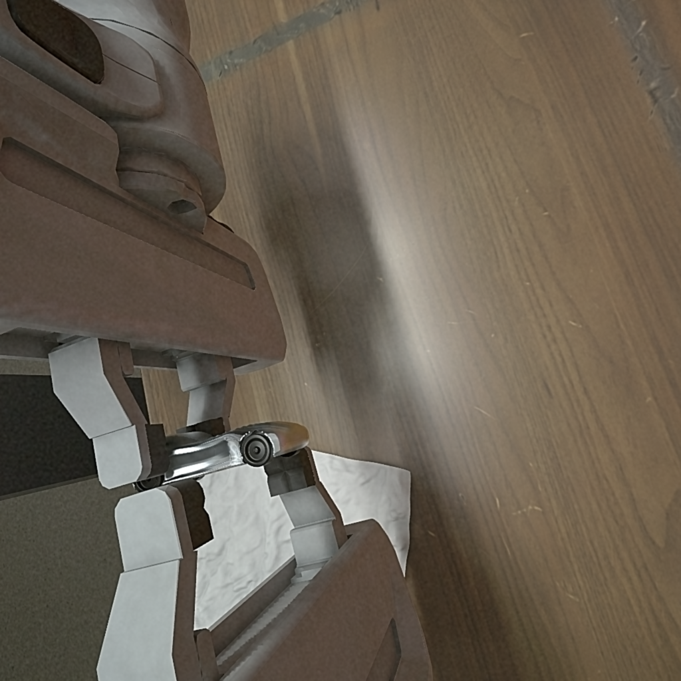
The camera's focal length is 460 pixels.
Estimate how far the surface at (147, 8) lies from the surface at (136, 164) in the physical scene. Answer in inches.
2.9 inches.
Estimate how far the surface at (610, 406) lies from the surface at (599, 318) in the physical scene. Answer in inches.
2.4 inches.
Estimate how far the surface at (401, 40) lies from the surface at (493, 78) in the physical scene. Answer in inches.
3.4 inches.
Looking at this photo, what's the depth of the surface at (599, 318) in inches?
12.4 inches.
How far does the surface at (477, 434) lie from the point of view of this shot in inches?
13.1 inches.
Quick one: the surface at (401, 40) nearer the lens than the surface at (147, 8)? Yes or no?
No.
